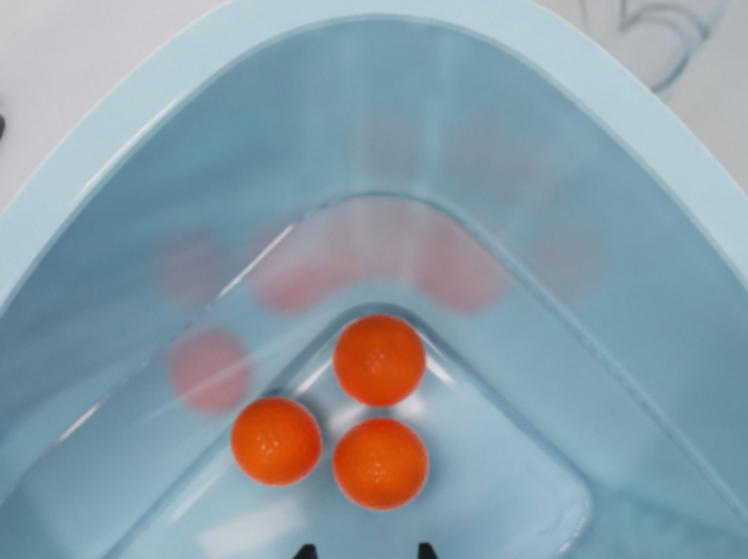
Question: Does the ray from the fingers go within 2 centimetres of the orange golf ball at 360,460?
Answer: yep

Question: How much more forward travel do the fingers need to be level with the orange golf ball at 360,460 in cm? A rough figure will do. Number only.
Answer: 6

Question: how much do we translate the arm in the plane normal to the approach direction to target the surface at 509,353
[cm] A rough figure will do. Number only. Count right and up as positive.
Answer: (5, 4)

